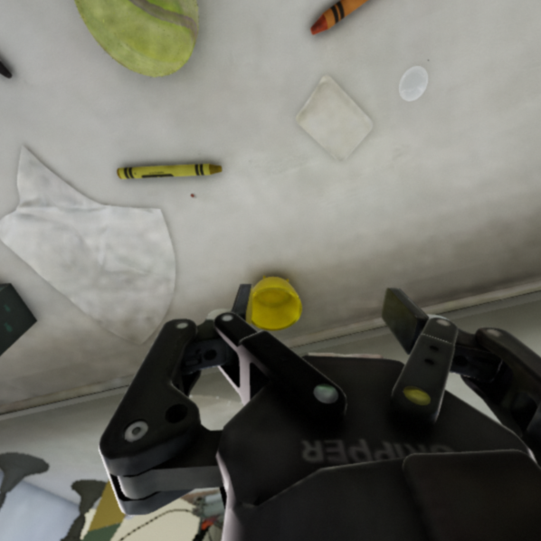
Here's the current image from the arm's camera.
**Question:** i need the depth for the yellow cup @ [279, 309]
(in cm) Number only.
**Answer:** 30

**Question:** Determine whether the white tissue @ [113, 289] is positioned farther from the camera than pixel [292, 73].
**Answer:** Yes

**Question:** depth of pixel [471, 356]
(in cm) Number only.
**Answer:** 11

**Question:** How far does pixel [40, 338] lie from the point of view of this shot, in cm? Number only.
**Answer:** 34

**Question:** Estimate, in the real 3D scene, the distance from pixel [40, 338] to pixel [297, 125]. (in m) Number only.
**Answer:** 0.40

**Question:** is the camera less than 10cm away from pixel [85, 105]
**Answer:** No

